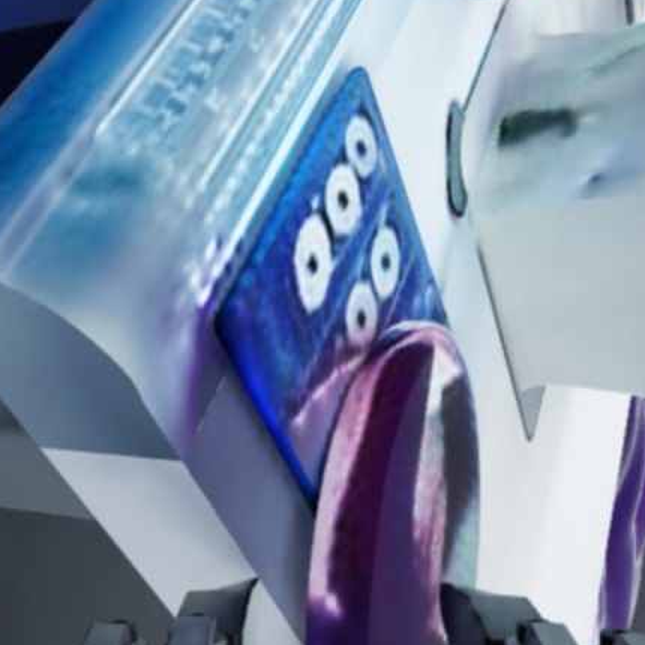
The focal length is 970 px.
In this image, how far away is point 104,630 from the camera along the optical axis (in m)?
0.14

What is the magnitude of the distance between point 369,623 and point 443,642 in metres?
0.06

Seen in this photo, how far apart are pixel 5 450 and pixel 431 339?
0.939 feet

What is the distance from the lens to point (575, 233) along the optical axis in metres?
0.37

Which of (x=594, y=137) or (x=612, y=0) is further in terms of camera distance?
(x=612, y=0)

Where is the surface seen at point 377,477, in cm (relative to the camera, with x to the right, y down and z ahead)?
(1.4, 4.0, 24.9)

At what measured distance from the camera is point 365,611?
0.24 metres

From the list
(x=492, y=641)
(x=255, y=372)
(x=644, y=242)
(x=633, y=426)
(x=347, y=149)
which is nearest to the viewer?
(x=492, y=641)

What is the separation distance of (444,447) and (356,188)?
0.08 meters

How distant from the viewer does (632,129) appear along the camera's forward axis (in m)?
0.38

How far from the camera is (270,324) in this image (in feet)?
0.76

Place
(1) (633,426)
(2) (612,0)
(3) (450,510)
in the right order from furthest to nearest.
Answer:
1. (1) (633,426)
2. (2) (612,0)
3. (3) (450,510)

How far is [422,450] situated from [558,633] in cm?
12.8

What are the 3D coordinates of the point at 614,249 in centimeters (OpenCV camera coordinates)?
(11.0, -2.7, 37.2)

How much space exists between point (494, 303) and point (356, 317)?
0.496 ft

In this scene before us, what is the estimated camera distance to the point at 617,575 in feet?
2.82

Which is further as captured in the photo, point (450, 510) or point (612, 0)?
point (612, 0)

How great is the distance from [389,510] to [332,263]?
67mm

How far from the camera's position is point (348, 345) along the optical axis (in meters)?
0.27

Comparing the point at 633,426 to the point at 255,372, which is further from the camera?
the point at 633,426

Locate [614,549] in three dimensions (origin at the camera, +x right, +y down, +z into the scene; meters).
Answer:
(0.257, 0.200, 0.865)

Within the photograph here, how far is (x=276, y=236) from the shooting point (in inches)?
9.15

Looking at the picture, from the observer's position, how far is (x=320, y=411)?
0.836 ft
